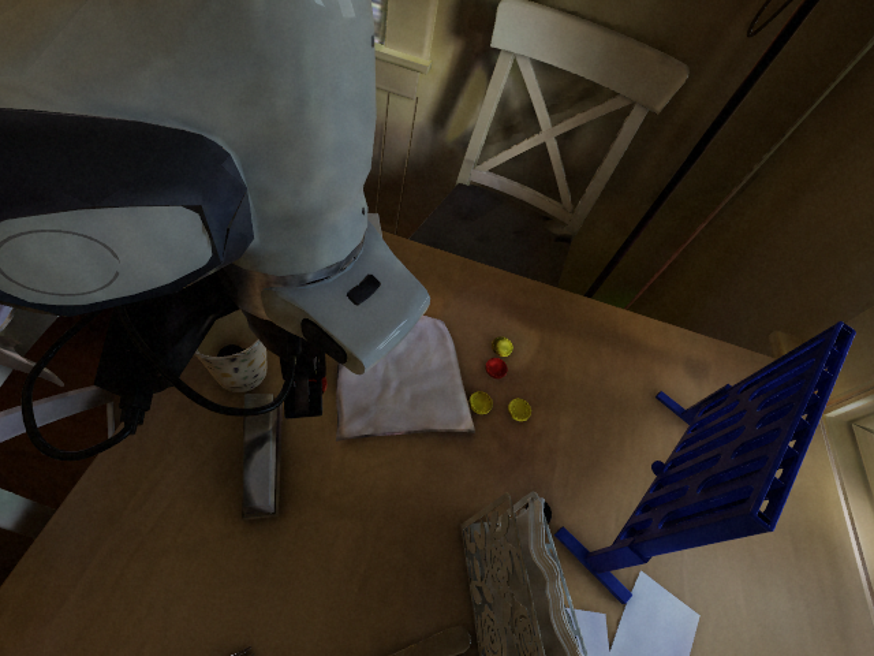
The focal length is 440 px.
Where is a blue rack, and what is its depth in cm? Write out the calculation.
Position in the image: (717, 458)
Opposite edges: (615, 598), (801, 344)
Size in pixels = sqrt((801 - 615)**2 + (598 - 344)**2) = 315 px
True size ~ 33.6 cm
Depth = focal length * true size / size in pixels = 440 * 33.6 / 315 = 46.9 cm
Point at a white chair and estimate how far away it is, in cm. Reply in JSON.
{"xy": [503, 219], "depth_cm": 115.8}
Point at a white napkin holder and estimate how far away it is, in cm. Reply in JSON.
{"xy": [488, 643], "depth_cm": 41.7}
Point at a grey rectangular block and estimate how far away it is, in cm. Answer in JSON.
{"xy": [258, 462], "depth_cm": 46.5}
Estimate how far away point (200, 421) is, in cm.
52.0
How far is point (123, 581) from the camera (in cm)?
42.5
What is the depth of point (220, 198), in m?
0.156
